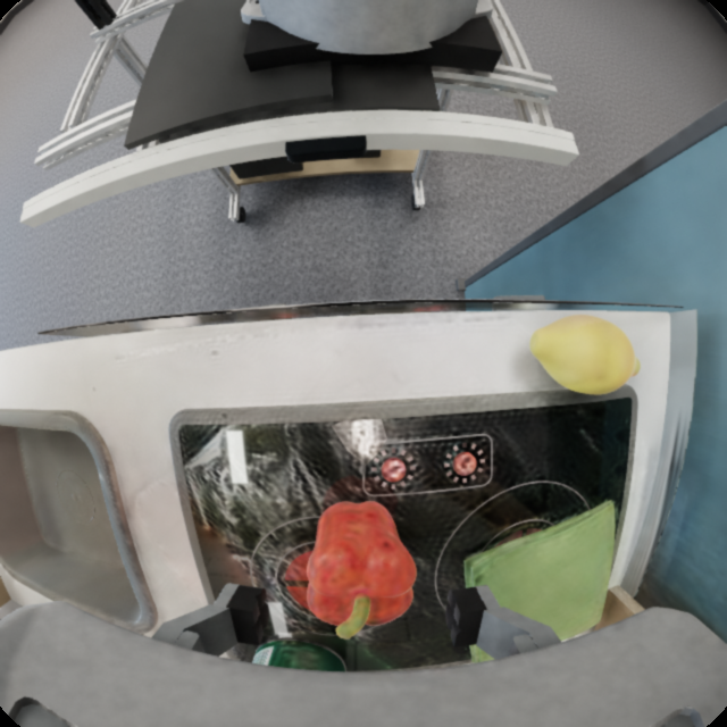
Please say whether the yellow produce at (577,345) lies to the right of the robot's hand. Yep
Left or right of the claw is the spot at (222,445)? Left
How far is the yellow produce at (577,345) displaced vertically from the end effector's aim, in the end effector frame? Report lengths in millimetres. Up: 99 mm
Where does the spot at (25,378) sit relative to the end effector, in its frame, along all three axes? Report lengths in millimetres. Left: 248 mm / up: 80 mm / forward: 59 mm
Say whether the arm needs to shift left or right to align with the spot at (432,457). Right
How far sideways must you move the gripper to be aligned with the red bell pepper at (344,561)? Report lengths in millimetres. Left: 5 mm
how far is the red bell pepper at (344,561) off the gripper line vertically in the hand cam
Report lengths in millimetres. Up: 15 mm
